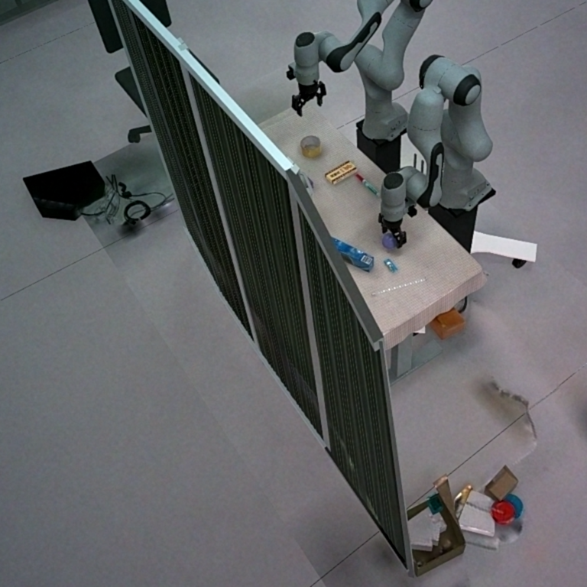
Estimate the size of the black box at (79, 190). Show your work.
True size: about 39.7 cm
Edge pixels: (34, 202), (105, 184)
Apparent size = sqrt((105 - 34)^2 + (202 - 184)^2) = 73 px
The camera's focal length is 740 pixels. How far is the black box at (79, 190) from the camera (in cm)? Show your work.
Distance from the camera = focal length * true size / apparent size = 740 * 39.7 / 73 = 402.4 cm
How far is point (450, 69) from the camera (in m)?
2.352
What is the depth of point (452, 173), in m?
2.785
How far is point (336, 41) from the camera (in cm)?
263.4
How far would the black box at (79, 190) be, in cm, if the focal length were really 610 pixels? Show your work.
Distance from the camera = focal length * true size / apparent size = 610 * 39.7 / 73 = 331.7 cm
